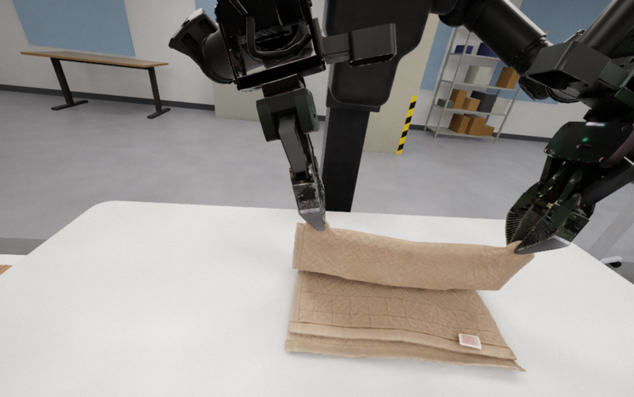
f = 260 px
Operator: In this picture, how far from the camera is the towel @ [348, 268]?
Robot: 16.0 inches
Operator: Guess how far point [484, 10] is from the lens.
Robot: 24.1 inches
Operator: depth of point [195, 231]
Robot: 21.8 inches
